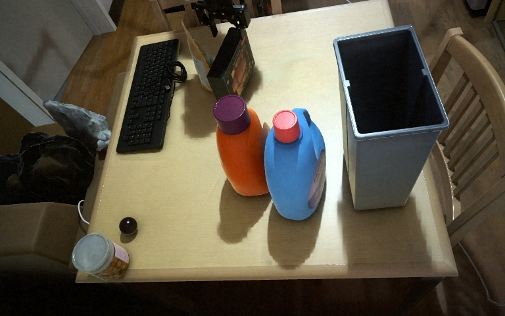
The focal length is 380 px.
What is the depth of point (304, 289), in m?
1.591
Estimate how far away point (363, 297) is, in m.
1.530
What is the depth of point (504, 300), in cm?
143.0
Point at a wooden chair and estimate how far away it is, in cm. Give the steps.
Position in the image: (457, 49)
Edges: (465, 39), (472, 229)
Apparent span = √((472 - 465)² + (229 - 39)²) = 190 px
Actual span ≈ 48.9 cm
Distance from the camera = focal length × actual span / apparent span = 380 × 48.9 / 190 = 97.8 cm
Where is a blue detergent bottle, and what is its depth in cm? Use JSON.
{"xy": [295, 160], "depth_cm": 74.6}
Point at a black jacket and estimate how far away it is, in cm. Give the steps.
Position in the image: (56, 176)
Edges: (19, 158), (92, 179)
Apparent span = √((92 - 19)² + (179 - 158)²) = 76 px
Actual span ≈ 23.9 cm
Distance from the camera = focal length × actual span / apparent span = 380 × 23.9 / 76 = 119.5 cm
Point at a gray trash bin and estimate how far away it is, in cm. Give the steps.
Position in the image: (395, 64)
Edges: (378, 30), (407, 199)
Apparent span = √((407 - 378)² + (199 - 30)²) = 171 px
Actual span ≈ 36.7 cm
Distance from the camera = focal length × actual span / apparent span = 380 × 36.7 / 171 = 81.6 cm
